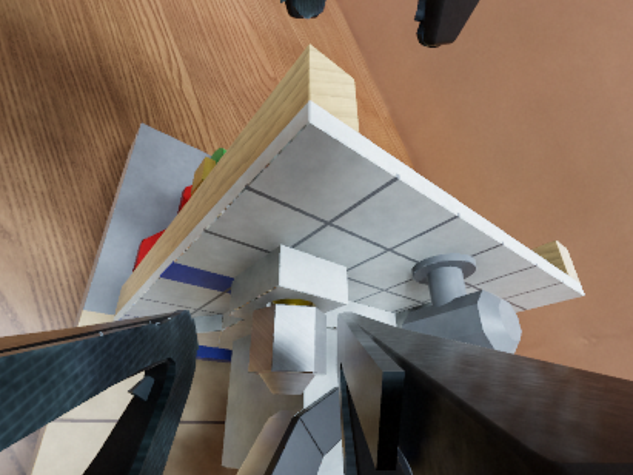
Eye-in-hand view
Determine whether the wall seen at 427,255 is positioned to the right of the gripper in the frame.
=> yes
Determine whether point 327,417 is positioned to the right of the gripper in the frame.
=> yes
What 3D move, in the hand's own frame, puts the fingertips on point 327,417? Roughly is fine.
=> 2 cm to the right / 4 cm down / 2 cm forward
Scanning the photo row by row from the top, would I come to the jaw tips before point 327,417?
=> yes
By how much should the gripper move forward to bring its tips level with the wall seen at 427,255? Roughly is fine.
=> 3 cm
